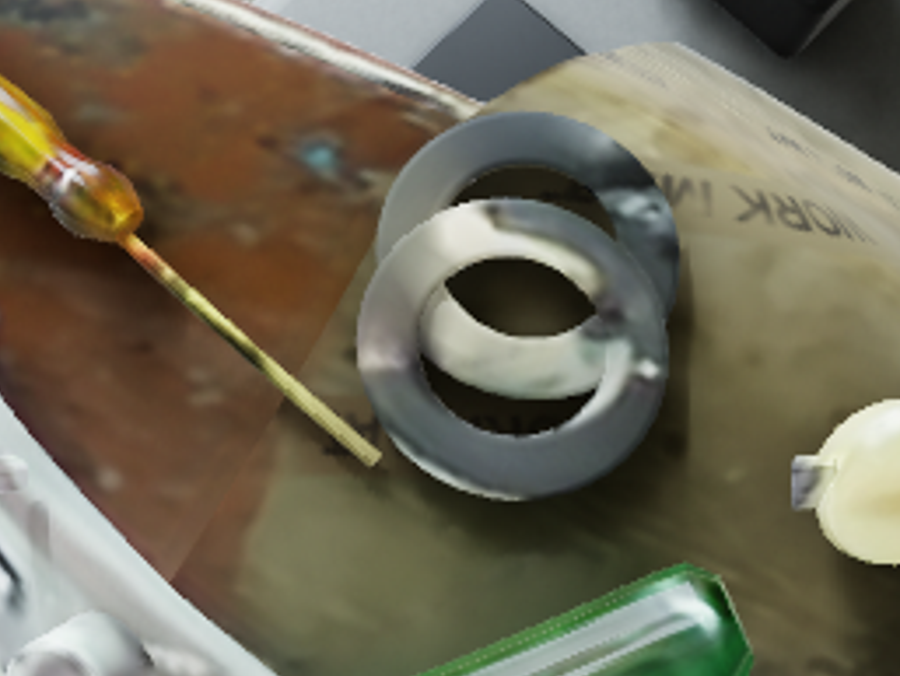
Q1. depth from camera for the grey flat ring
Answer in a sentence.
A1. Looking through the camera, the grey flat ring is about 190 millimeters away.

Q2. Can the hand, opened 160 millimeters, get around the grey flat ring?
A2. yes

